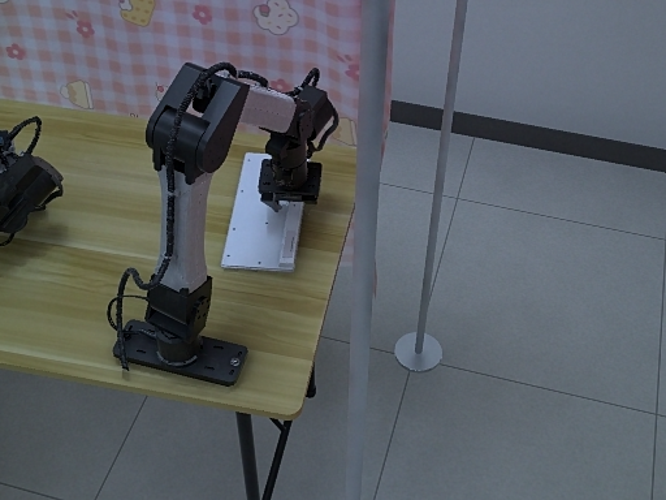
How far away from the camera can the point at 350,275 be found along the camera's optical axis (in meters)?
2.520

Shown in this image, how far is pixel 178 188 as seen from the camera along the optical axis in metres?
1.208

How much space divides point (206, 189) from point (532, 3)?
1.599 metres

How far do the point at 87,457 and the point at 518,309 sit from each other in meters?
1.148

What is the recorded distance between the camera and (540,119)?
2806 mm

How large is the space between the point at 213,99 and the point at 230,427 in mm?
1195

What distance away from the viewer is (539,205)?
2.709 m

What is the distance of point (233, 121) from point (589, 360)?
145.2cm

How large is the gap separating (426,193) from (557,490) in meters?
0.991

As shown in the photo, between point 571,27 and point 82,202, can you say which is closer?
point 82,202

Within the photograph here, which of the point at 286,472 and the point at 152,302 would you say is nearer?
the point at 152,302

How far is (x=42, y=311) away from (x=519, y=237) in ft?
4.978

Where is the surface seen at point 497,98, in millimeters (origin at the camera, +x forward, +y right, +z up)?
(2795, 498, 459)

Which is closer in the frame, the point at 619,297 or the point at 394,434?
the point at 394,434

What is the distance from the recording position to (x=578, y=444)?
216.9cm

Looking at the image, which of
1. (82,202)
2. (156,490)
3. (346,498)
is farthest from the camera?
(156,490)

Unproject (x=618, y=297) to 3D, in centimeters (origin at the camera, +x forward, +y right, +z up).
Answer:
(247.3, 76.5, -12.7)

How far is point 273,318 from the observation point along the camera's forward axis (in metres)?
1.478

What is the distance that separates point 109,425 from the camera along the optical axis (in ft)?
7.209

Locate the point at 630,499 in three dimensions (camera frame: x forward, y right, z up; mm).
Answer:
(2076, 668, -560)

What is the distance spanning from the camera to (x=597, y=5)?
2.489 meters

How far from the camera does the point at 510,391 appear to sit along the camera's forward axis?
2.269 metres

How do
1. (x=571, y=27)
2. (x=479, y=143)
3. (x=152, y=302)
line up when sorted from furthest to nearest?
(x=479, y=143) > (x=571, y=27) > (x=152, y=302)
